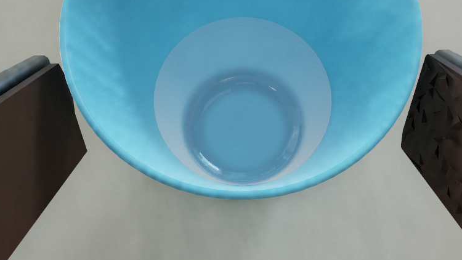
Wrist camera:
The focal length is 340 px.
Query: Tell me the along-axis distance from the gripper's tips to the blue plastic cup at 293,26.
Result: 0.042 meters
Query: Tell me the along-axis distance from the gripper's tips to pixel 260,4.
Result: 0.042 meters
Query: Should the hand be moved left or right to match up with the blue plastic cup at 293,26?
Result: right
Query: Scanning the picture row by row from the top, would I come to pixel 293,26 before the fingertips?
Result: yes
